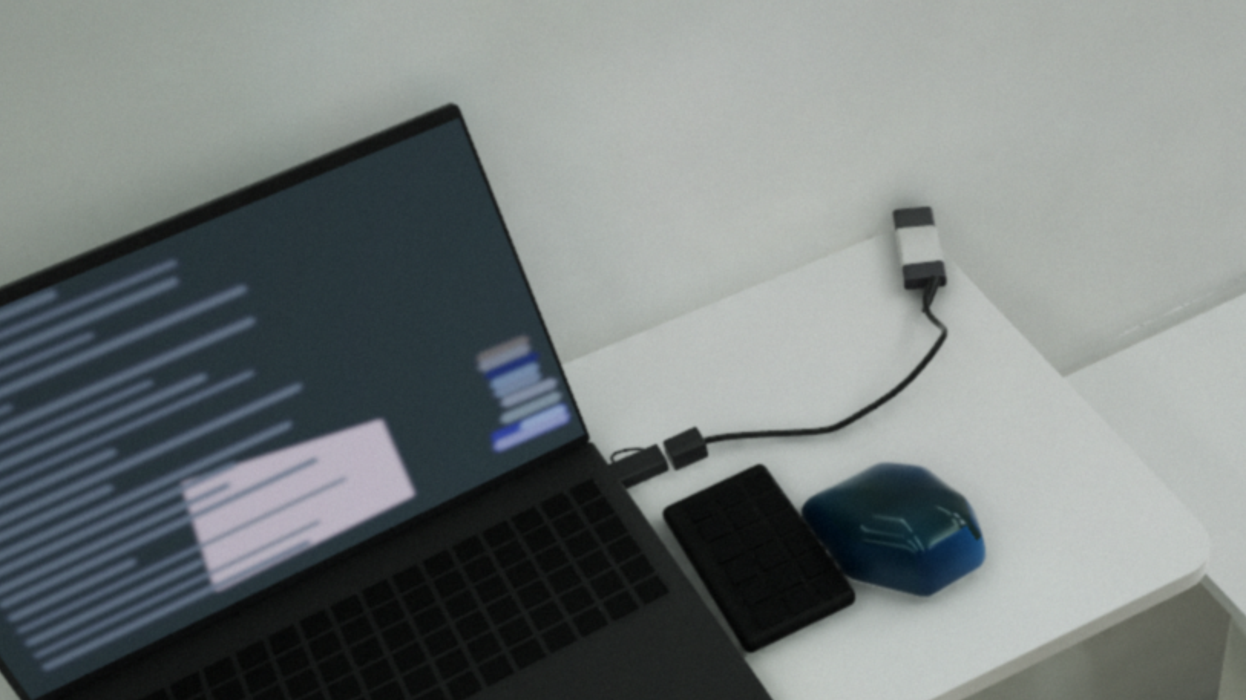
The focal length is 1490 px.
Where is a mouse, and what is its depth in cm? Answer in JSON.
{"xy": [908, 553], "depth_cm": 79.8}
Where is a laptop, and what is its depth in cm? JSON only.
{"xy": [226, 463], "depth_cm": 81.9}
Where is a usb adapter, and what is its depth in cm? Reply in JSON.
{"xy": [923, 265], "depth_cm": 98.7}
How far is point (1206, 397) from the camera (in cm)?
117.6
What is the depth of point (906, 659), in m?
0.792
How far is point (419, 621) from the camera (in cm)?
83.5
